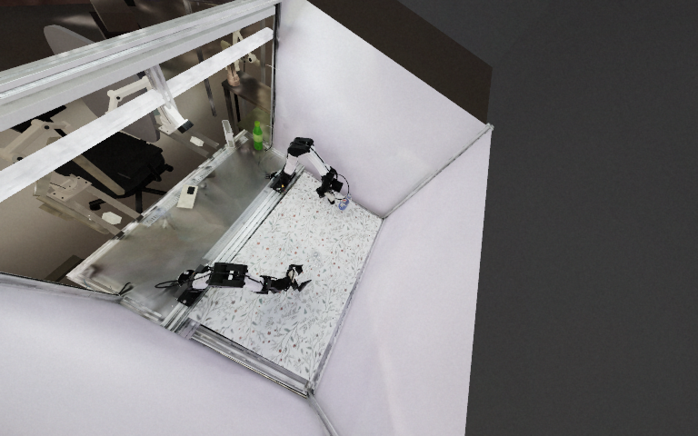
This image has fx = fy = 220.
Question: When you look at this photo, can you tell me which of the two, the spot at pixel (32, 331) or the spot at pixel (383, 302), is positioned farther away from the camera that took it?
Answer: The spot at pixel (383, 302).

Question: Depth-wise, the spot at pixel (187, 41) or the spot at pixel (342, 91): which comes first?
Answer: The spot at pixel (187, 41).

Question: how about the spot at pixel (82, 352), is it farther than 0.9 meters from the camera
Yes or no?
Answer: No.

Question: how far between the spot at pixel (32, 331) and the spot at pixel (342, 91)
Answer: Around 1.236 meters.

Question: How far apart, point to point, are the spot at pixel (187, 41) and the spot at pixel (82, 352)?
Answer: Around 0.832 meters.

